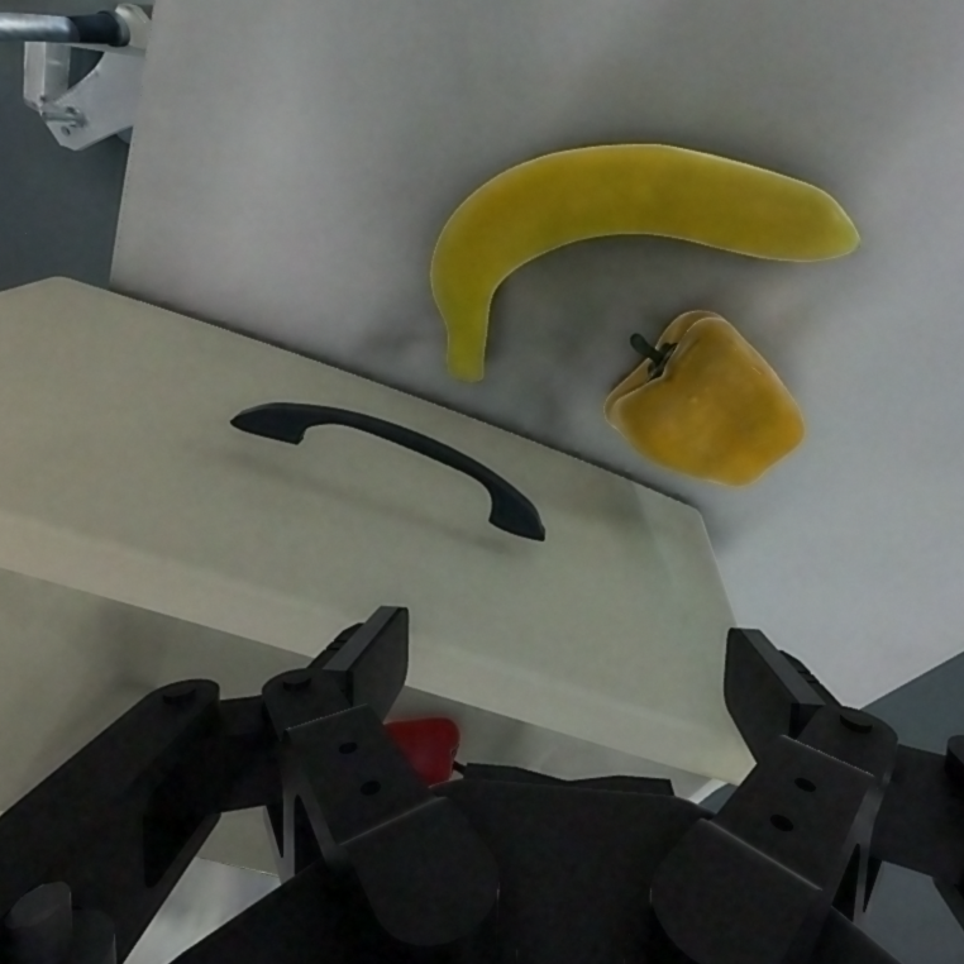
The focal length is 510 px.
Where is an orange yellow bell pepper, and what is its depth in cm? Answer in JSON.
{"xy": [697, 407], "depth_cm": 22.1}
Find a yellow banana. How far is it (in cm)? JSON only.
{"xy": [709, 189], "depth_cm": 19.9}
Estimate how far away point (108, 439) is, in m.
0.188
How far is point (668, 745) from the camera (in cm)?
19.1
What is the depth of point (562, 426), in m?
0.303
